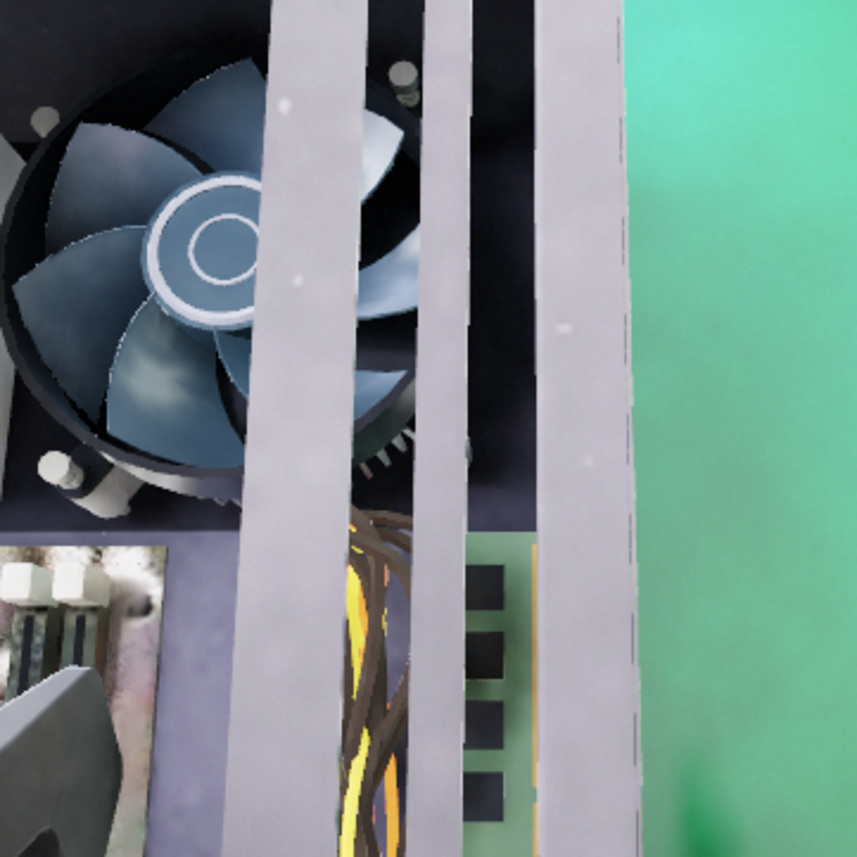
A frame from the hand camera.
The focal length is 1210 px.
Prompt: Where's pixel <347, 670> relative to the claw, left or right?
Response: left

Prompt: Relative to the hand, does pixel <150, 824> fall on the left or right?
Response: left

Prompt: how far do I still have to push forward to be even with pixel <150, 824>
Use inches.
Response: 3.5

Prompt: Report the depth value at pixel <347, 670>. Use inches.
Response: 8.5

